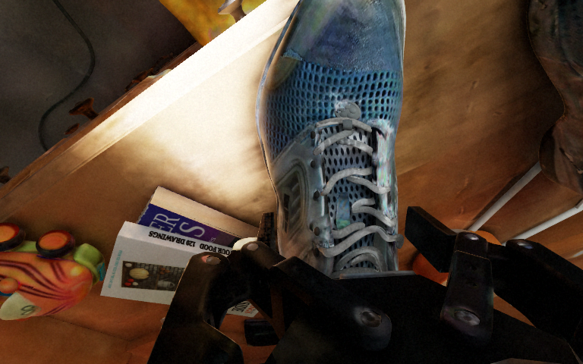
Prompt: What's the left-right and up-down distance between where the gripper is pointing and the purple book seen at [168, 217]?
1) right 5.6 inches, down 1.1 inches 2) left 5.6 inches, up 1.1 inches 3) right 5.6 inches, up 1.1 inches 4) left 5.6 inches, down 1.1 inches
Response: 4

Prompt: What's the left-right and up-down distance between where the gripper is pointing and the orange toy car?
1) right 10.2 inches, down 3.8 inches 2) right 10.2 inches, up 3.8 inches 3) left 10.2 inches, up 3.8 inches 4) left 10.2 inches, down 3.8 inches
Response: 4

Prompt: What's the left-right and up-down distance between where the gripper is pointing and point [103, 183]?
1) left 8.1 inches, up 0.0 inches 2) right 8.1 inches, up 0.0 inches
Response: 1

